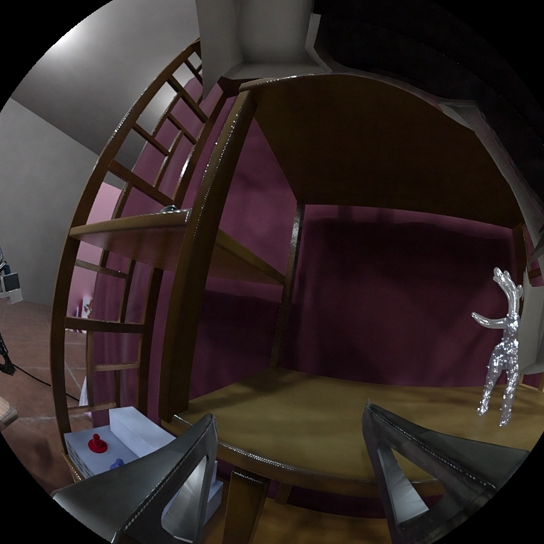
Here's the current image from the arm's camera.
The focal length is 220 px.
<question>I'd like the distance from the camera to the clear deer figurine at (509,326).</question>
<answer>It's about 9.4cm away.</answer>
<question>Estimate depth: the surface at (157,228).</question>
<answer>Depth: 15.1cm.</answer>
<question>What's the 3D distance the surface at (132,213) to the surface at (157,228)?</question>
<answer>Just about 67.3cm.</answer>
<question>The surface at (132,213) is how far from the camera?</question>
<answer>Roughly 65.3cm from the viewpoint.</answer>
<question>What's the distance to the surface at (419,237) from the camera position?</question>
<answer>Approximately 32.4cm.</answer>
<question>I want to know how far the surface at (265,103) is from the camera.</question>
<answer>17.7cm from the camera.</answer>
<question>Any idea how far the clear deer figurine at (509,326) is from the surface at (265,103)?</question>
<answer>About 30.4cm apart.</answer>
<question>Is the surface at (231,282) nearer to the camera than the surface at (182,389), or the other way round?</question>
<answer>The surface at (182,389) is the nearer one.</answer>
